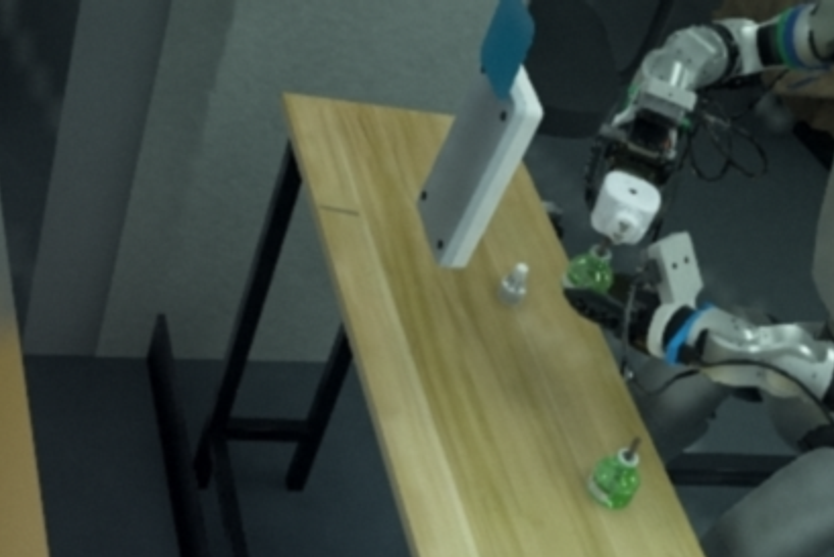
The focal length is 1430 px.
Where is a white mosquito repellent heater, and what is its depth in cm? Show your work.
Pixel: (620, 217)
Edge pixels: (597, 200), (650, 221)
Span in the image = sqrt((650 - 597)^2 + (221 - 200)^2) = 57 px
Actual span ≈ 5.2 cm
Depth = focal length * actual span / span in the image = 1430 * 5.2 / 57 = 130.5 cm
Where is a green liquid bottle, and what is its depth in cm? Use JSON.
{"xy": [582, 276], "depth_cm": 137.7}
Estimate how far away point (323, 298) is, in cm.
230.7
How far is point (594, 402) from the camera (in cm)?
147.7
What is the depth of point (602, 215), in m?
1.319
